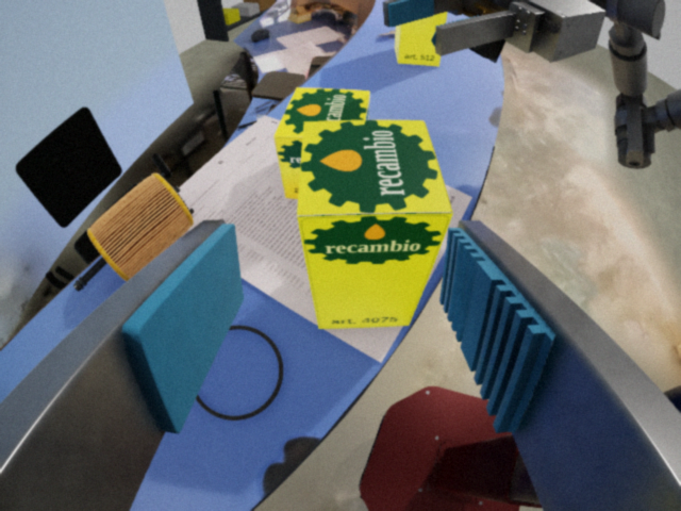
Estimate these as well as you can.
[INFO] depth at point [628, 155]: 409 mm
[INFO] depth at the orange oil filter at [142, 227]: 270 mm
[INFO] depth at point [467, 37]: 210 mm
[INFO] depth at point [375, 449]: 969 mm
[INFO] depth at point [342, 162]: 175 mm
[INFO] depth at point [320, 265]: 193 mm
